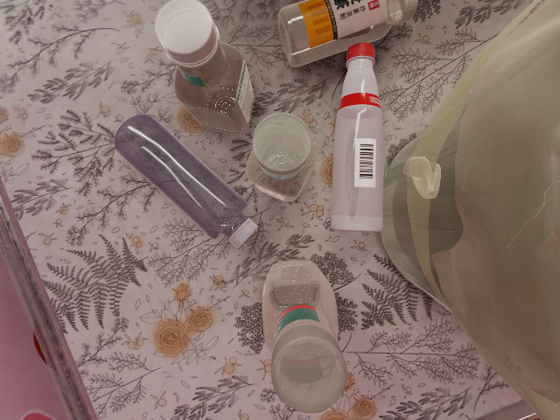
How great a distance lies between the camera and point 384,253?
363 mm

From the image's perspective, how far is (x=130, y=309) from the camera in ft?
1.19

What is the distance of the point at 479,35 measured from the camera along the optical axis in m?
0.37

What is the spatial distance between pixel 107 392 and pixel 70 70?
15.37 inches

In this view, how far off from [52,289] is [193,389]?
8.22 inches

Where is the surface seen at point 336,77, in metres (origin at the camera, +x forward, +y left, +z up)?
(0.366, -0.068, 0.160)

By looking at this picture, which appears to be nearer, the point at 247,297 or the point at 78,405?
the point at 247,297

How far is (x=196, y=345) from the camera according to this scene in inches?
14.28

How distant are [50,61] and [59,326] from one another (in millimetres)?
343

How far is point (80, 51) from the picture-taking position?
0.37 m

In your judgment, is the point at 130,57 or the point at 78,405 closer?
the point at 130,57

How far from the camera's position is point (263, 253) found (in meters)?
0.36

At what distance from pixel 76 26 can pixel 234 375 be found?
0.46 metres

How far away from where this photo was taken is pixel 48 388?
15.40 inches

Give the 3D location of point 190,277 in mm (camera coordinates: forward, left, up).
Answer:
(364, 108, -81)

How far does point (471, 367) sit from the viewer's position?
36.0cm

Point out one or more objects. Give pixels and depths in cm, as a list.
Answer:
- clear plastic bottle (303, 297): 22.4 cm
